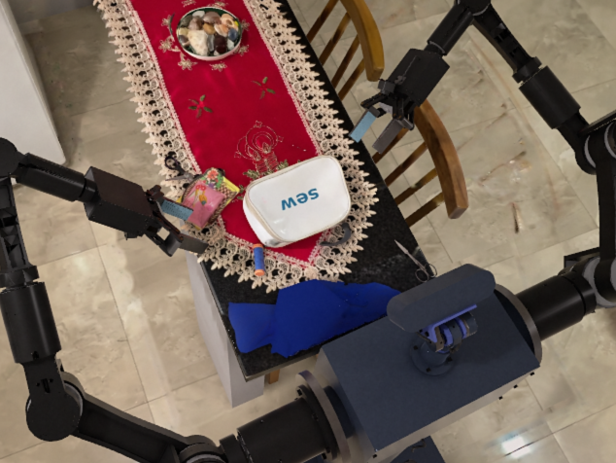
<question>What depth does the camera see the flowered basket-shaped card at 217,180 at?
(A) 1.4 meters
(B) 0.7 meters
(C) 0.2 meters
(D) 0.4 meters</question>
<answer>A</answer>
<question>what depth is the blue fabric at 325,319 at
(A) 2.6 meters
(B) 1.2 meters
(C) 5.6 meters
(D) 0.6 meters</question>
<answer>B</answer>
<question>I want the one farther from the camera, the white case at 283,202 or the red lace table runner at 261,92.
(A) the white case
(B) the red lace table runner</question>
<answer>B</answer>
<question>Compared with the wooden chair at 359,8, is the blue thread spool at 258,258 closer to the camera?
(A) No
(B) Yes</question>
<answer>B</answer>
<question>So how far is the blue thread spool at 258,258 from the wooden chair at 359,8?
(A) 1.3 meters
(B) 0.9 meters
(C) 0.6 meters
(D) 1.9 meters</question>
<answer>B</answer>
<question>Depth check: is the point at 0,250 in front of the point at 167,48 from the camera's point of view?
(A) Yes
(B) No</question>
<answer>A</answer>
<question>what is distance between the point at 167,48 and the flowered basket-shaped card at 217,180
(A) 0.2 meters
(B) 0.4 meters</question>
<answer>B</answer>
